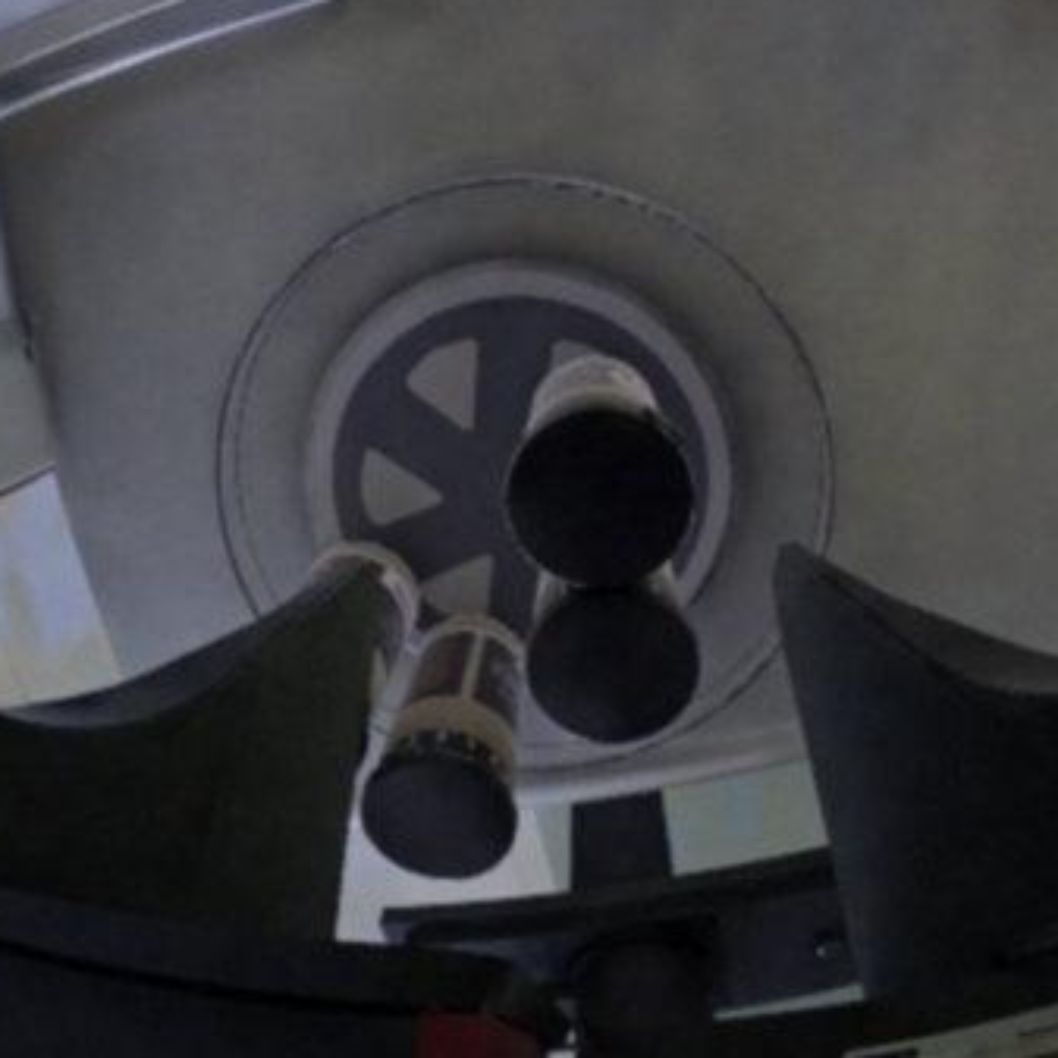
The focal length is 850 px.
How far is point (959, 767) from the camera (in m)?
0.077
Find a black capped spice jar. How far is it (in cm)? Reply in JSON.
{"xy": [488, 692], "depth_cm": 24.9}
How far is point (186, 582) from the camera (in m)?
0.310
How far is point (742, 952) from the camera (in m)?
0.340
